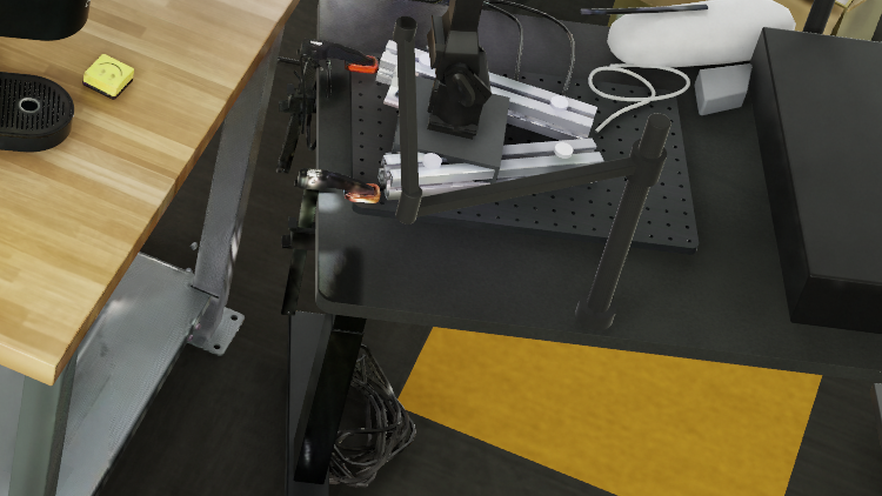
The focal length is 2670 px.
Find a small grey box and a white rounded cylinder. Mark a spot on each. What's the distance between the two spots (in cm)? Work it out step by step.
Small grey box: pixel (715, 96), depth: about 367.2 cm
White rounded cylinder: pixel (632, 42), depth: about 369.8 cm
Offset across the image: about 13.3 cm
Depth offset = 369.8 - 367.2 = 2.6 cm
Straight-line distance = sqrt(offset across the image^2 + depth offset^2) = sqrt(13.3^2 + 2.6^2) = 13.6 cm
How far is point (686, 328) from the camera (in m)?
3.37
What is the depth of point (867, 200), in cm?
346.6
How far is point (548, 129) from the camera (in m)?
3.58
